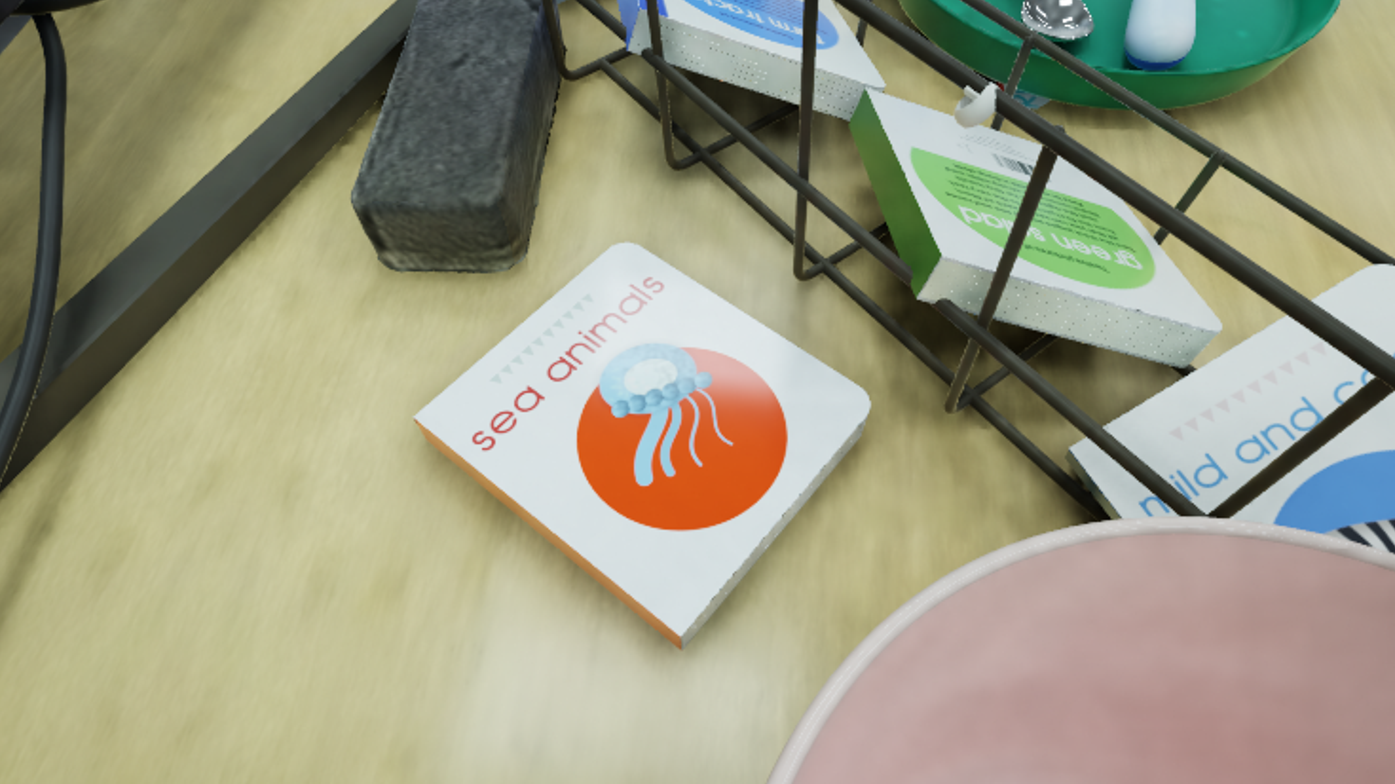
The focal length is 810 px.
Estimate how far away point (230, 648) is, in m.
0.211
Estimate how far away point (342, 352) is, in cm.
25.8
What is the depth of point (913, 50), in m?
0.160
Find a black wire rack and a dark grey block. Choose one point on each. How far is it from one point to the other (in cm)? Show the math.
Black wire rack: at (982, 93), depth ~ 15.2 cm
Dark grey block: at (469, 185), depth ~ 25.2 cm
Offset in the image plane ~ 12.7 cm
Depth offset = 25.2 - 15.2 = 10.0 cm
Distance = sqrt(offset in the image plane**2 + depth offset**2) = sqrt(12.7**2 + 10.0**2) = 16.2 cm
